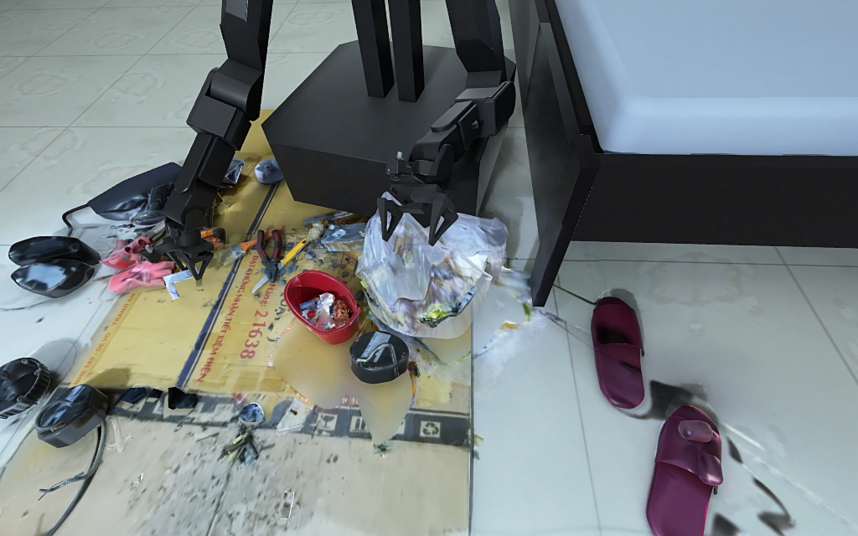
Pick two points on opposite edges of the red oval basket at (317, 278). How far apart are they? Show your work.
Actual size ≈ 20.1 cm
Edges: (294, 276), (355, 332)
Size in the image = √((355 - 294)² + (332 - 276)²) = 83 px
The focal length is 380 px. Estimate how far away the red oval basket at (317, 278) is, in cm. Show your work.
Depth = focal length · actual size / size in the image = 380 · 20.1 / 83 = 92.0 cm
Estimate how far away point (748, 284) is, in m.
0.949
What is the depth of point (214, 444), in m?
0.776
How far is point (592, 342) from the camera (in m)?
0.869
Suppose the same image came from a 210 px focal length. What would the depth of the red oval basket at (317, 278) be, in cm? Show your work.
Depth = focal length · actual size / size in the image = 210 · 20.1 / 83 = 50.9 cm
